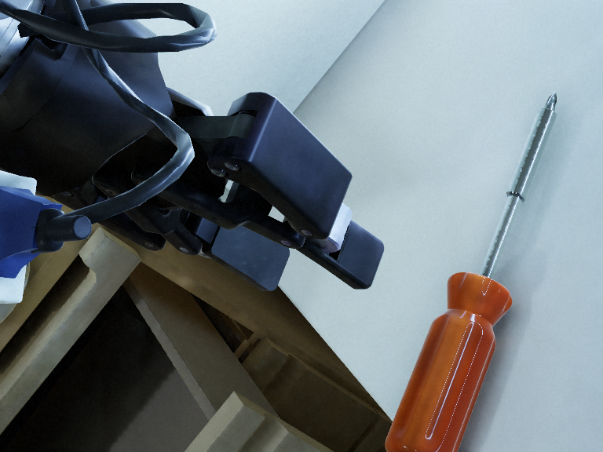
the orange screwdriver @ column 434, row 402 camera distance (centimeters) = 59.7
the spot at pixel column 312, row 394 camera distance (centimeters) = 120.5
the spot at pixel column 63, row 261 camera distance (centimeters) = 108.2
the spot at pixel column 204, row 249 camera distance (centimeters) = 58.2
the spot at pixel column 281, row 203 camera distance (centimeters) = 49.3
